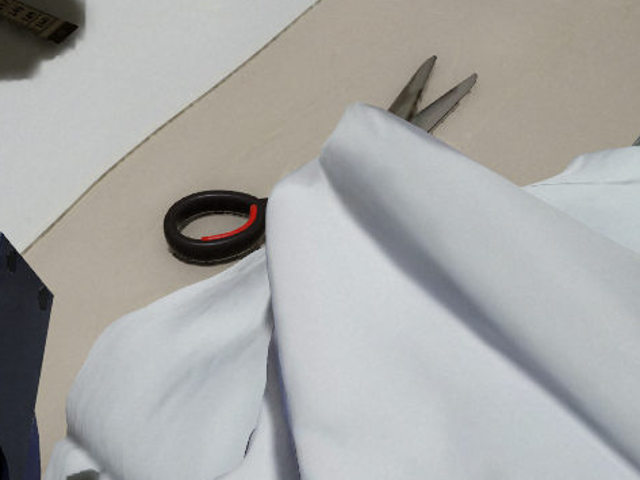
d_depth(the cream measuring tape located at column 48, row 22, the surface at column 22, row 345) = 35 cm
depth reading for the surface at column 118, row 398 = 33 cm
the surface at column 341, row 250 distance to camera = 27 cm
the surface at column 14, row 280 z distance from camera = 24 cm
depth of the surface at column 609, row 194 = 35 cm
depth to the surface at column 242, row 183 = 52 cm
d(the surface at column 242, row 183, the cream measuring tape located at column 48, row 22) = 16 cm
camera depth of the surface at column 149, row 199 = 52 cm
